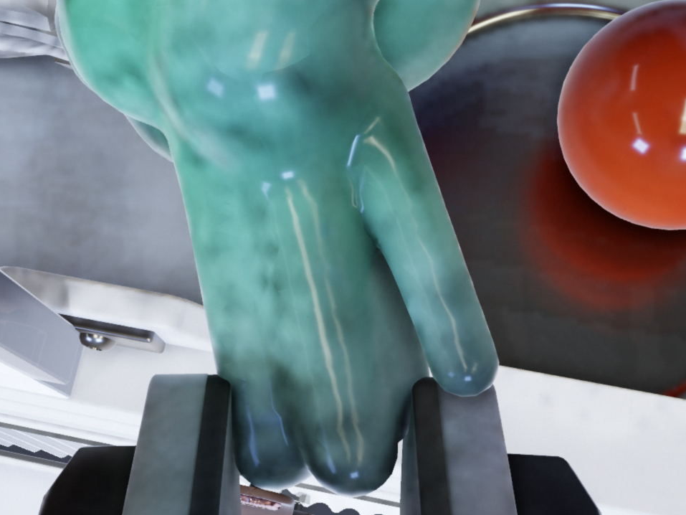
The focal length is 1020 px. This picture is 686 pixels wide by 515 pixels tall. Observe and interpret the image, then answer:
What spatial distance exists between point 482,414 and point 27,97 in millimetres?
155

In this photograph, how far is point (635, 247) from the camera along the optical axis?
0.618ft

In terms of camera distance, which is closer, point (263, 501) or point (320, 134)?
point (320, 134)

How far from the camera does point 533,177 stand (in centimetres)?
19.3

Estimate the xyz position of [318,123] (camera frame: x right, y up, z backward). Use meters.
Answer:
(-0.002, 0.009, -0.070)

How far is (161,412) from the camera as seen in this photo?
7.6cm

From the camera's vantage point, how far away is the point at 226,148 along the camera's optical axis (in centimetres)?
7.2

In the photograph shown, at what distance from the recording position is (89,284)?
0.14 metres

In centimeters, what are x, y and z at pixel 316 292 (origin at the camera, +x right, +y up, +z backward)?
(-0.2, -0.2, -7.3)

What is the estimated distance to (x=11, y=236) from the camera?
0.648 feet

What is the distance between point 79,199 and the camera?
7.84 inches

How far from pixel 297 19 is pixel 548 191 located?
132 mm

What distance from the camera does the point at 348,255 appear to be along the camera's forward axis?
0.07m

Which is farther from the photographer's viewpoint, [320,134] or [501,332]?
[501,332]

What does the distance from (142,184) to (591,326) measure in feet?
0.29

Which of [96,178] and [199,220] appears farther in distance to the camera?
[96,178]

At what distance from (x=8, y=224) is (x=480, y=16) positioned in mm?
101
